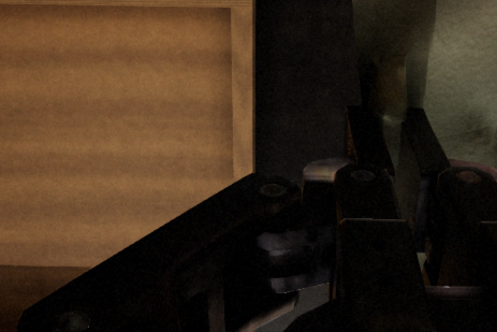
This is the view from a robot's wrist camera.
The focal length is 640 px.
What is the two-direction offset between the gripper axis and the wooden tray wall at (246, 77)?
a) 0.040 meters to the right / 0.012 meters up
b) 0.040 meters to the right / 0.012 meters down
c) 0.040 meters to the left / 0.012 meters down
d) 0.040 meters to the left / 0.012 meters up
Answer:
c)
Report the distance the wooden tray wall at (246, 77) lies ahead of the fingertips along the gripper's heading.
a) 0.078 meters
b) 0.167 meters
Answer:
a)
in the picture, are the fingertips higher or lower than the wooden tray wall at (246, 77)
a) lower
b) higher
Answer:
a)
